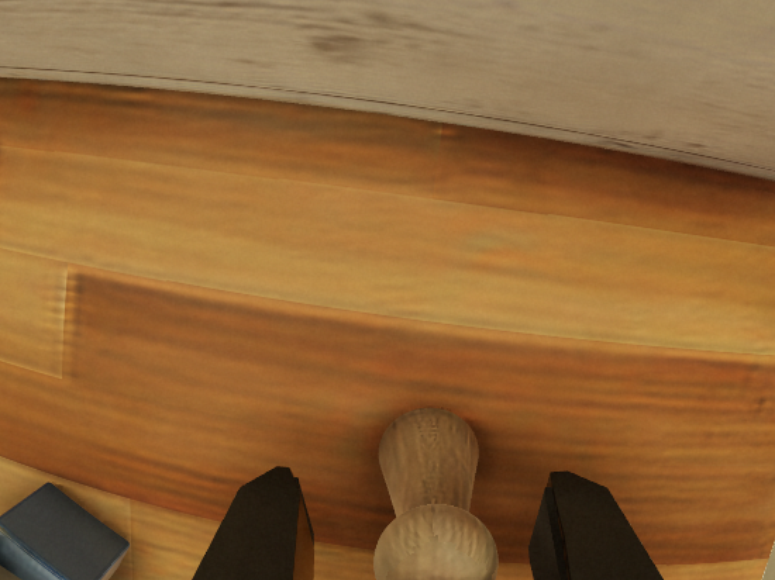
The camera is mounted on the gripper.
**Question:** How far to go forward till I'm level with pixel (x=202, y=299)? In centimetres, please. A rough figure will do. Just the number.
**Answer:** 5

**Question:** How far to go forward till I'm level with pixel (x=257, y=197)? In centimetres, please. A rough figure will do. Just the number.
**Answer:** 6

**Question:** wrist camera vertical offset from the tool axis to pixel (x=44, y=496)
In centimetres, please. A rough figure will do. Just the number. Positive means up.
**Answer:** -3

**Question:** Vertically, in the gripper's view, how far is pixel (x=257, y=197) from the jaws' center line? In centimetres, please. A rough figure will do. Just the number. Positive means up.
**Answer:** 3

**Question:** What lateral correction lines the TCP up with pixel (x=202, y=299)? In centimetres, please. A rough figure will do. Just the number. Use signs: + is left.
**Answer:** 5

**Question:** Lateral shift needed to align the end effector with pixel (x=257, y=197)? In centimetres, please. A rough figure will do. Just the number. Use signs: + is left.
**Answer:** 4

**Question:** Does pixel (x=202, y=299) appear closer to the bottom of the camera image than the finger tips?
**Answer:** no

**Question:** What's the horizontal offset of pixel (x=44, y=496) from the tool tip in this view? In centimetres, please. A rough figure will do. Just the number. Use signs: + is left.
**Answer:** 10

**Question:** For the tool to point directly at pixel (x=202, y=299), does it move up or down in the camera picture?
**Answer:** up

